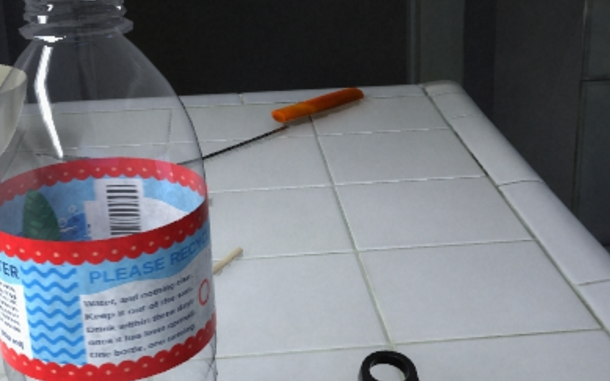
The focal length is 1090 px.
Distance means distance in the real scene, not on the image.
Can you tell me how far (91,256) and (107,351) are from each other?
1.07 inches

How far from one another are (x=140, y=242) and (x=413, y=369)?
176 mm

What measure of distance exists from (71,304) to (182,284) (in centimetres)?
2.9

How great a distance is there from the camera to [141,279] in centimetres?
27.7

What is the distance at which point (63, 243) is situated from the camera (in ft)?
0.884

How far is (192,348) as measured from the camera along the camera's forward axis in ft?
0.970

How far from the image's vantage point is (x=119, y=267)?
0.898 ft

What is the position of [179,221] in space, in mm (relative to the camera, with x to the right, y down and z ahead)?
(-32, 8, 281)

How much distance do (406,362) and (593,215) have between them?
1.526m

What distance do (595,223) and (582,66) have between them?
0.934ft

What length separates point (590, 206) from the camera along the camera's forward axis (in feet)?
6.137

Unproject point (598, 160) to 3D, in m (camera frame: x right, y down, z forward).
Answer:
(0.501, -0.051, 1.841)

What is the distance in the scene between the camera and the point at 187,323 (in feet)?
0.958

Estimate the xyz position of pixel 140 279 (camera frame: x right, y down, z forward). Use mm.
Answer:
(-42, 23, 277)

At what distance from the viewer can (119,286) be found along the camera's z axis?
0.903 feet

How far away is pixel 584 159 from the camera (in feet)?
6.028

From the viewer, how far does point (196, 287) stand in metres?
0.293
